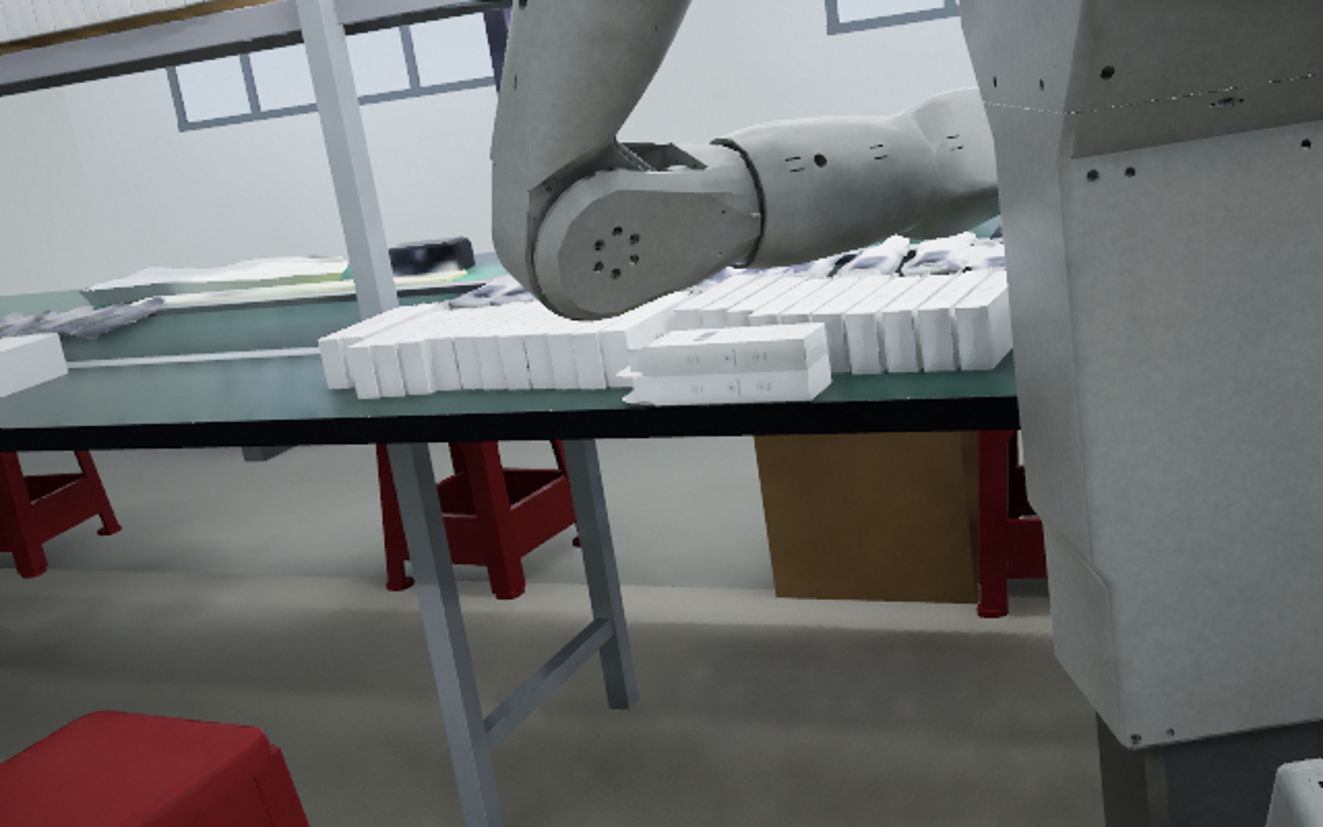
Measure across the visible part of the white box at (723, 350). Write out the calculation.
Physical size ≈ 19.0 cm
Opposite edges: (628, 356), (826, 345)
Size in pixels = √((826 - 628)² + (356 - 345)²) = 198 px
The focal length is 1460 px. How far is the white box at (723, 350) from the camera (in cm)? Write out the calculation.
Distance = focal length · physical size / size in pixels = 1460 · 19.0 / 198 = 140.1 cm
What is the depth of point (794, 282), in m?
1.592
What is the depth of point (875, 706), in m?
2.357
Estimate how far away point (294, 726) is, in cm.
262.0
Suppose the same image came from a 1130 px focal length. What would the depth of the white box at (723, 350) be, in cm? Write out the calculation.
Distance = focal length · physical size / size in pixels = 1130 · 19.0 / 198 = 108.4 cm
